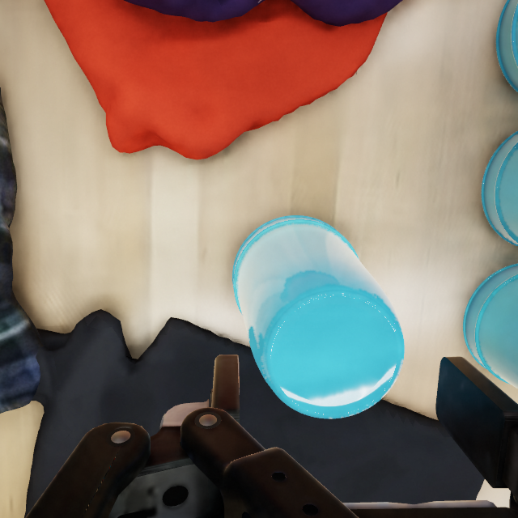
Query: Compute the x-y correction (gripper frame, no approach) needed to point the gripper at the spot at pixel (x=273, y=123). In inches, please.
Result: left 0.4 in and up 3.4 in
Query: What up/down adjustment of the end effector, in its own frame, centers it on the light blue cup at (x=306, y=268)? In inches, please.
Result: up 1.1 in
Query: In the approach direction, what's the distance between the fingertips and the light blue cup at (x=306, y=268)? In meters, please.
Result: 0.032 m
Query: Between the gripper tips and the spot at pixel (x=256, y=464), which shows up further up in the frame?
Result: the gripper tips
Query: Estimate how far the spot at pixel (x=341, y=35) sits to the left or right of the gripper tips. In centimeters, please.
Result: right 2.2 cm
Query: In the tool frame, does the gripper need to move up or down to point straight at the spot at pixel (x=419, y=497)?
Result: down
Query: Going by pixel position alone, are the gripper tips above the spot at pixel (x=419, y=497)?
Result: yes
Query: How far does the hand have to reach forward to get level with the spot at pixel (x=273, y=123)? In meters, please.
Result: 0.131 m
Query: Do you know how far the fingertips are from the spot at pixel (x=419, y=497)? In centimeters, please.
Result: 18.9 cm
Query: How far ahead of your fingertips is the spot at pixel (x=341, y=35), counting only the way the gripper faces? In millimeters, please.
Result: 115 mm
